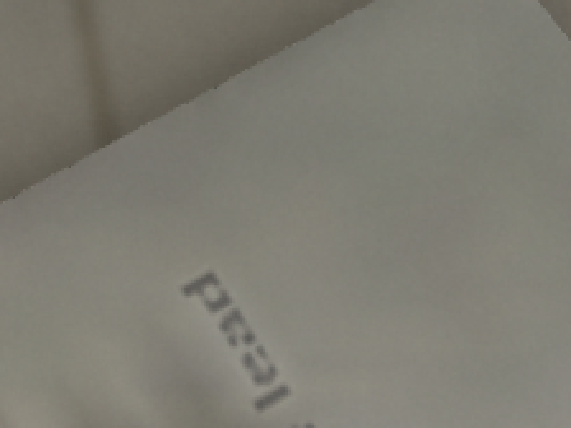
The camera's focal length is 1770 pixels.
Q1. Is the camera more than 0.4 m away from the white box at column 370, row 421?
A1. No

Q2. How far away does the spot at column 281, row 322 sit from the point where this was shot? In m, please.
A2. The distance between the camera and the spot at column 281, row 322 comes out to 0.182 m.

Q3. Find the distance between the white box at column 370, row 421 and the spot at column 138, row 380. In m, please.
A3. Going straight from the white box at column 370, row 421 to the spot at column 138, row 380 covers 0.024 m.

